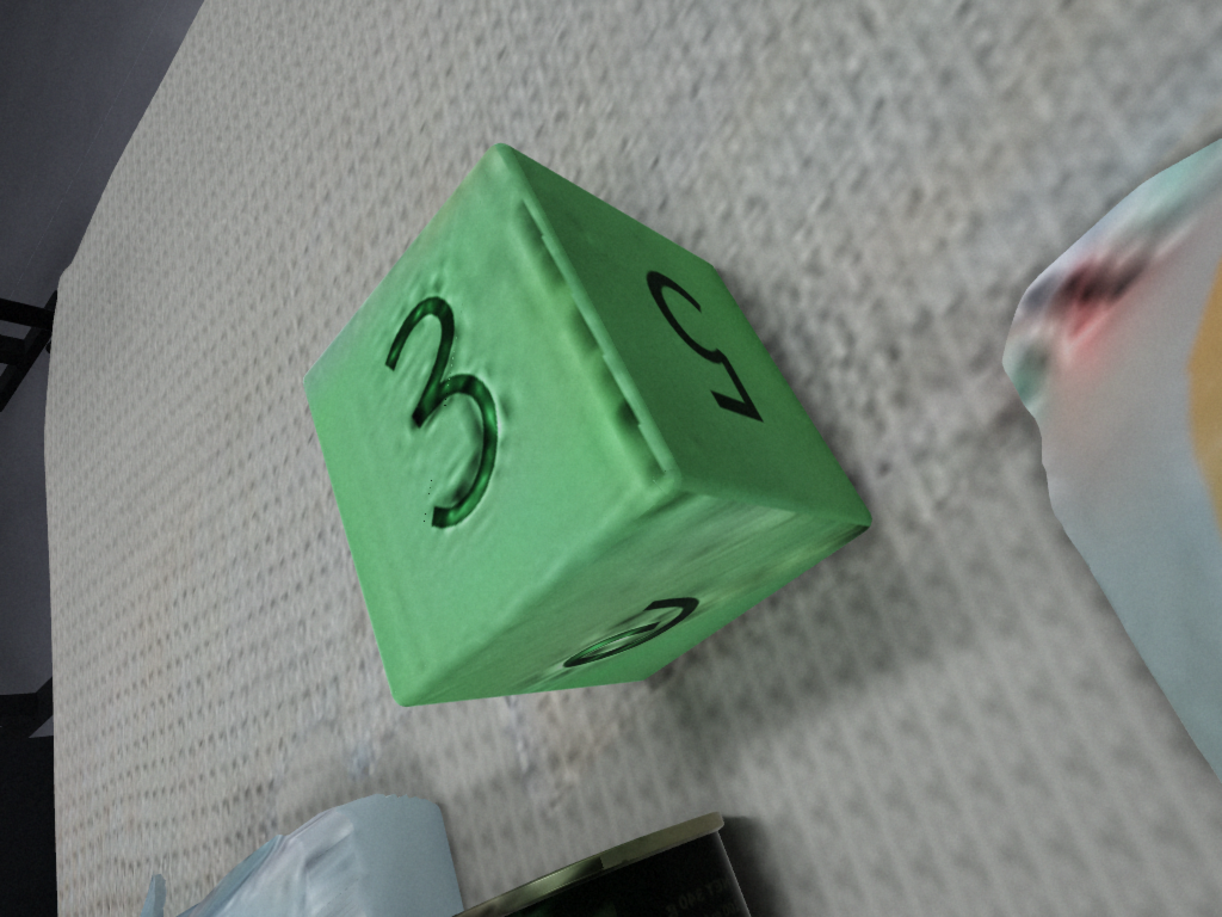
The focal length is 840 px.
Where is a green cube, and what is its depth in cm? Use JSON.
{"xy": [576, 405], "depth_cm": 12.0}
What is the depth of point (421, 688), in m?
0.134
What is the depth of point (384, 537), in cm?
14.4
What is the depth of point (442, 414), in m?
0.139
